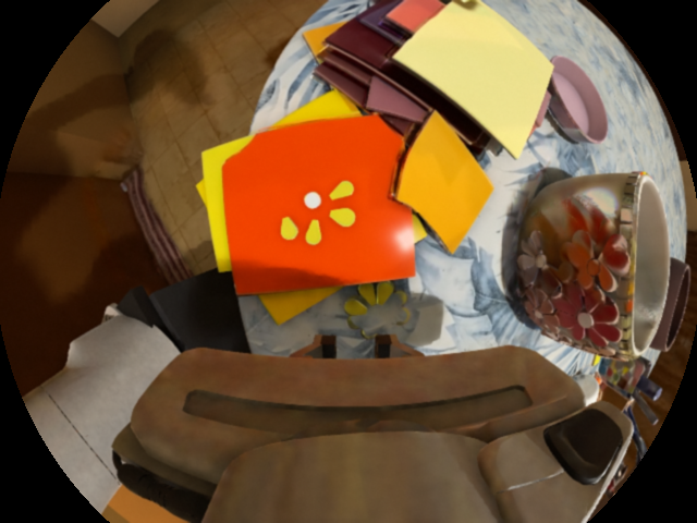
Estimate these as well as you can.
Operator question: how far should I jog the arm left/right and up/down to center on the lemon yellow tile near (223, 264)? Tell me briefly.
10.9cm to the left and 5.3cm up.
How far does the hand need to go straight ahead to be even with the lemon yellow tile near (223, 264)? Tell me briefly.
About 2.6cm, forward only.
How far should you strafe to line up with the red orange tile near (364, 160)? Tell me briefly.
0.7cm to the right, roughly.
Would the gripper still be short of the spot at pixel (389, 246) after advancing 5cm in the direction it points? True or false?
false
